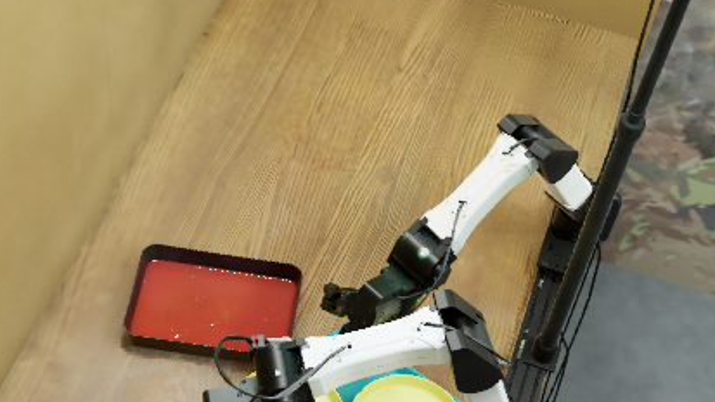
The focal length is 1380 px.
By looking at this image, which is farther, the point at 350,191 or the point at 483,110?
the point at 483,110

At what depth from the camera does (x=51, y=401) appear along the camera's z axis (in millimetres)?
2141

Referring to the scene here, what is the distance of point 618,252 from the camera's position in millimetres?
3307

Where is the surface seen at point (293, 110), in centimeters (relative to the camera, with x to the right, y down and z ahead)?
(-11.9, -16.9, 257.3)

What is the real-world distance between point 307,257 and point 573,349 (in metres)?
1.036

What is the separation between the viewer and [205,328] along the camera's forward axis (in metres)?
2.241

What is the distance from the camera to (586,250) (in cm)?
202.3

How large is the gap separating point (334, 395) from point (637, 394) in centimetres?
117.5

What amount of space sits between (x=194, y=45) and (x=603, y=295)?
3.997 ft

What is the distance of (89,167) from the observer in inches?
88.41

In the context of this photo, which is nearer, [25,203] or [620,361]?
[25,203]

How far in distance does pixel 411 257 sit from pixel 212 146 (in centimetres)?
64.4

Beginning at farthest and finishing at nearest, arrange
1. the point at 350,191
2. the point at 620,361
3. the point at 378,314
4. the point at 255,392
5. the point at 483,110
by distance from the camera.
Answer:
1. the point at 620,361
2. the point at 483,110
3. the point at 350,191
4. the point at 378,314
5. the point at 255,392

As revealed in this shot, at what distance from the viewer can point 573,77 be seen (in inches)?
106.31

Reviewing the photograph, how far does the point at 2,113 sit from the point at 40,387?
521mm

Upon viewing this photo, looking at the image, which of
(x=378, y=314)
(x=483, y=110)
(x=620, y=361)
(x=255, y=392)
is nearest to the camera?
(x=255, y=392)

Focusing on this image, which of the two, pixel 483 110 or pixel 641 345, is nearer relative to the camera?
pixel 483 110

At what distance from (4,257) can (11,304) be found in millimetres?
116

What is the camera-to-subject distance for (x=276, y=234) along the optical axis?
238.6cm

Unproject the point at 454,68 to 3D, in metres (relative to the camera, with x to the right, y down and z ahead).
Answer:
(0.188, -0.256, 2.683)

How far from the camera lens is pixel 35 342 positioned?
7.232ft

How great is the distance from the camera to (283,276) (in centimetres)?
231.4

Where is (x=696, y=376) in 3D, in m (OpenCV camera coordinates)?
(0.781, 0.405, 3.166)
